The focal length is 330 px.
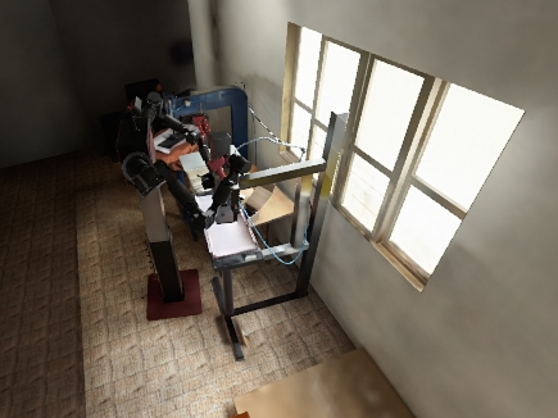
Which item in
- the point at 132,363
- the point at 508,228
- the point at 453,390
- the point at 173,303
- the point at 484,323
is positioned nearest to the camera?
the point at 508,228

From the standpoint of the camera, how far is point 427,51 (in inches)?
58.02

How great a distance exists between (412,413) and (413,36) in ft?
7.02

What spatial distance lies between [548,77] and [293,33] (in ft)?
4.95

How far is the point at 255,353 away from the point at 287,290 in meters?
0.63

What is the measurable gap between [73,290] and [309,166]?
2.39 meters

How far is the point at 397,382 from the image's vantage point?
2.37 metres

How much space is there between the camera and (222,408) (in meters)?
2.25

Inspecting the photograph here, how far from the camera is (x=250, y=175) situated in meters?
1.93

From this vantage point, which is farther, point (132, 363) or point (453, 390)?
point (132, 363)

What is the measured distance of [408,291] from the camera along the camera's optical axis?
2.01m

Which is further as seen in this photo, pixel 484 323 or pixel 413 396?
pixel 413 396

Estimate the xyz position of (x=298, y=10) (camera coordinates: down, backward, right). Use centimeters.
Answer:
(-121.0, -207.9, 8.1)

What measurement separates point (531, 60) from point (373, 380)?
2027 mm

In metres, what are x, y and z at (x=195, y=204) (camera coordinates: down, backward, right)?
(-0.021, -1.520, -0.412)

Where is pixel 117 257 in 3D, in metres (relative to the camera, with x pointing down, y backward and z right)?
(0.488, -3.067, -1.644)

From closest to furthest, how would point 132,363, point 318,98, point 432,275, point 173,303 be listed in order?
point 432,275 < point 318,98 < point 132,363 < point 173,303

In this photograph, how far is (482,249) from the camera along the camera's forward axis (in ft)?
5.10

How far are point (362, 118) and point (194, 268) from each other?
1.98 m

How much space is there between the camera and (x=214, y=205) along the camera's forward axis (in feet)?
5.19

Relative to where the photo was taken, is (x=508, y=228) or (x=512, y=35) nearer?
(x=512, y=35)

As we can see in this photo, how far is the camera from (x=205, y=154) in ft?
7.52

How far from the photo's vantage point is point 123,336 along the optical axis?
98.26 inches
